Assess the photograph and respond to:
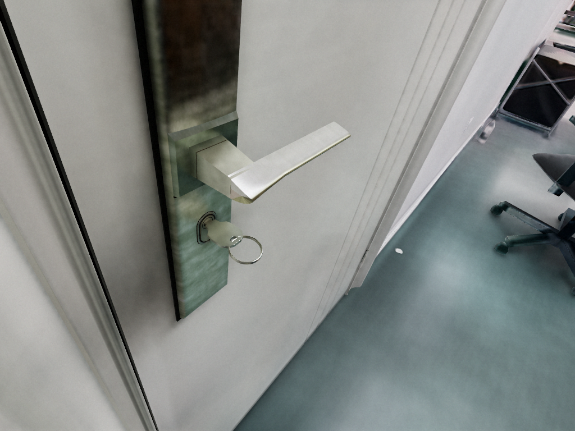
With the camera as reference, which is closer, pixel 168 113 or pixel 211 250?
pixel 168 113

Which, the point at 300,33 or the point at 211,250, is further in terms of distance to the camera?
the point at 211,250

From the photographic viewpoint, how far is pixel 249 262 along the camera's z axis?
0.885 feet

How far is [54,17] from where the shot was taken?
0.144m

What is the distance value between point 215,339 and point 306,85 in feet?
1.259

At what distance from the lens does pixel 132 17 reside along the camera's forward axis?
16.9 cm

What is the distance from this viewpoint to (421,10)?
0.471 meters

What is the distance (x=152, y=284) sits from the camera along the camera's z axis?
29.9 cm

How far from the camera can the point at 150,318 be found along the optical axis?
0.325m

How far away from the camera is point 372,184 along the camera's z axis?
78.8 cm

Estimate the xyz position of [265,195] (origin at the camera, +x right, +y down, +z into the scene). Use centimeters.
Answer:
(-2.6, -2.4, 38.3)

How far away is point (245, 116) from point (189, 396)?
0.474m

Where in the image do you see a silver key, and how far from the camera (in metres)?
(215, 230), 0.287 metres

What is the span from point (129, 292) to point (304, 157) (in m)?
0.188

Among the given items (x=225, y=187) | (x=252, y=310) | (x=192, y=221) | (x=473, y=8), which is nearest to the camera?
(x=225, y=187)

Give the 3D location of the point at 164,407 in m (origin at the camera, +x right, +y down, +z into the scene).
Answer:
(-0.178, 0.278, 0.473)

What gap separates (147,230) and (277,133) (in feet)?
0.520

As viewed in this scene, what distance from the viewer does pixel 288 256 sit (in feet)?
1.853
